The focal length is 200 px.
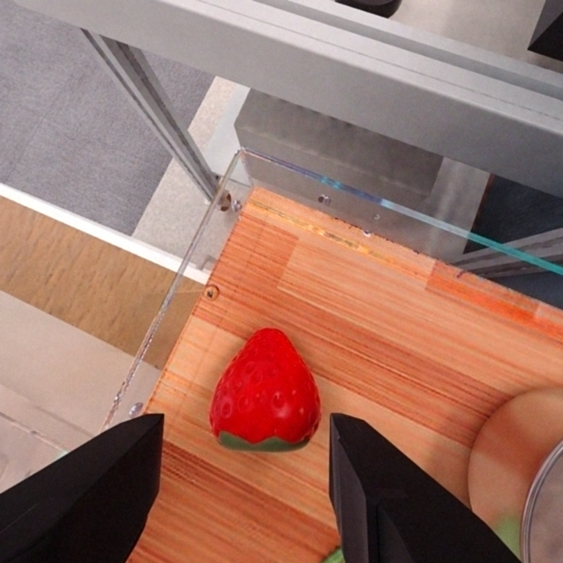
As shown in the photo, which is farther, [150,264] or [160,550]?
[150,264]

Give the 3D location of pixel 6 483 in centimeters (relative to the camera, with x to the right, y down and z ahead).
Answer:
(-13.5, 9.9, 10.0)

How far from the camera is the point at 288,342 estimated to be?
0.090m

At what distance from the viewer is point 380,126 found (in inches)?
6.31

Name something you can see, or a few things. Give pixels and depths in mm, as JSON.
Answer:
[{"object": "red strawberry", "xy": [274, 413], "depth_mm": 63}]

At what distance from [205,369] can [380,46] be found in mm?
220

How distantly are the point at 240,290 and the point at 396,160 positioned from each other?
37.1 cm

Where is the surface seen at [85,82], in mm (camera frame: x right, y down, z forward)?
(-723, -733, 753)

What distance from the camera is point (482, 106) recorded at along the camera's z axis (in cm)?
12.4

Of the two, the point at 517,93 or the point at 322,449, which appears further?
the point at 517,93

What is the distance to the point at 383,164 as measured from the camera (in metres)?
0.335

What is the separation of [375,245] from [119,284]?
262mm

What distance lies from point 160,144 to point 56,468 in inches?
36.77

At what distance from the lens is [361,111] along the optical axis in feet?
0.509

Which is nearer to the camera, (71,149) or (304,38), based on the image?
(304,38)

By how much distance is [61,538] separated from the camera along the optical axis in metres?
0.032

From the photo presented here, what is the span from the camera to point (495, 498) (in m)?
0.079

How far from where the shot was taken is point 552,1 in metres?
0.123
